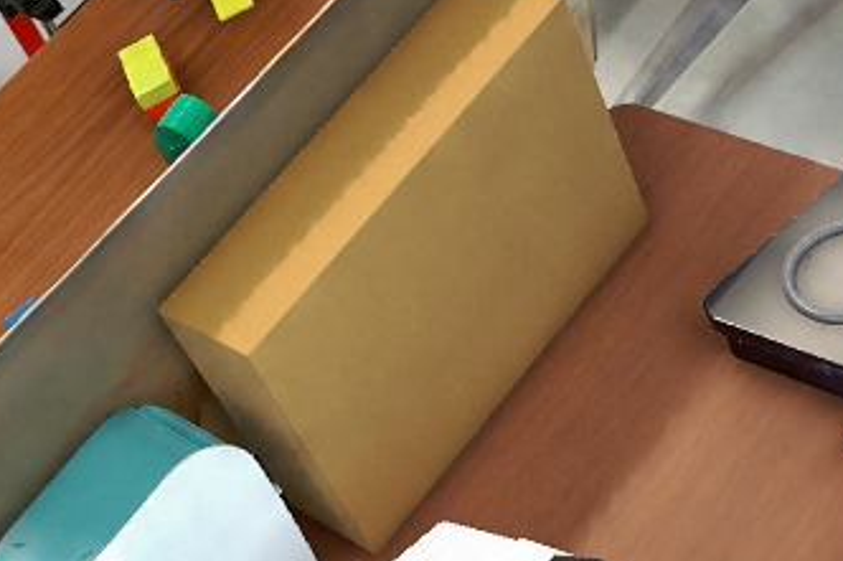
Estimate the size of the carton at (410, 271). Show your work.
Real size ≈ 32.7 cm
Edge pixels: (251, 448), (593, 71)
Size in the image = sqrt((593 - 251)^2 + (448 - 71)^2) = 509 px
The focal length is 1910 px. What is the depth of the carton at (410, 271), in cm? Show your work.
Depth = focal length * real size / size in the image = 1910 * 32.7 / 509 = 122.7 cm
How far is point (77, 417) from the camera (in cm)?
114.2
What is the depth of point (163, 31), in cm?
145.6
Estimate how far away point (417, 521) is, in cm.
124.2
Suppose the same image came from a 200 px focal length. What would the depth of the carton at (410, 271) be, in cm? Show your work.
Depth = focal length * real size / size in the image = 200 * 32.7 / 509 = 12.8 cm
